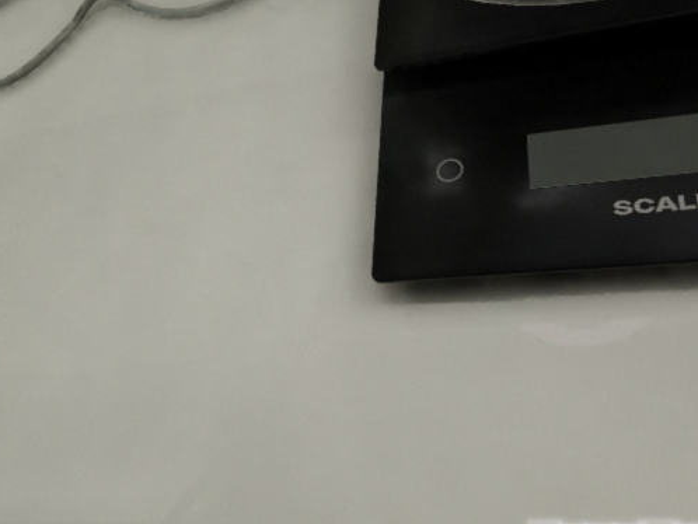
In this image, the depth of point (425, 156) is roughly 14cm.
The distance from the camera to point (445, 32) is 14cm.
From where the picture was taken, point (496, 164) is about 13cm away.
